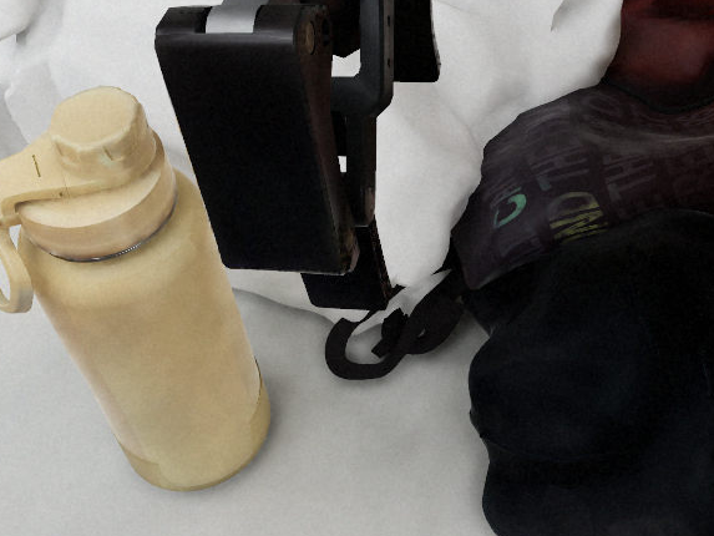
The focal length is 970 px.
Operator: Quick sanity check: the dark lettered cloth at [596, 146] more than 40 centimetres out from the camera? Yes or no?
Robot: yes
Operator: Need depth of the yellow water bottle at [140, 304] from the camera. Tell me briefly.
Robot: Maybe 44.4 centimetres.
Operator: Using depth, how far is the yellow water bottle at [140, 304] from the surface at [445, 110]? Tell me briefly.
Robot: Roughly 25.6 centimetres.
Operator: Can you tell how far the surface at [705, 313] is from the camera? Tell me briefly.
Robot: 54.3 centimetres, roughly.
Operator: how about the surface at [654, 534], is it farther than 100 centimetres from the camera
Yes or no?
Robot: no
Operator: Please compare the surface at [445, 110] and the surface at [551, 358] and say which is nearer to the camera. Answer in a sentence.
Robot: The surface at [551, 358] is the nearer one.
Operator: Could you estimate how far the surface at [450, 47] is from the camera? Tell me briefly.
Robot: 61.4 centimetres or so.
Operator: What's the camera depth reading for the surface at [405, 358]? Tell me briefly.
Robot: 63.6 centimetres from the camera.
